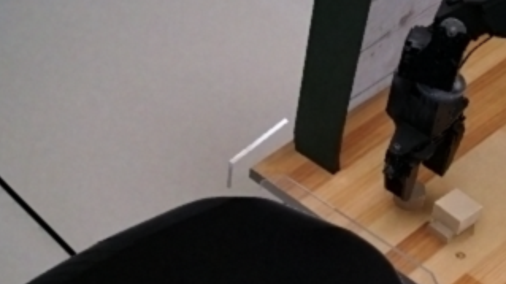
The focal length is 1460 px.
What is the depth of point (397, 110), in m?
1.18
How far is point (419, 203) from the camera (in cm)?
124.2
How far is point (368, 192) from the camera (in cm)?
125.6
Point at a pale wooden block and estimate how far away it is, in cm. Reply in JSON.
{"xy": [451, 211], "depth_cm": 121.0}
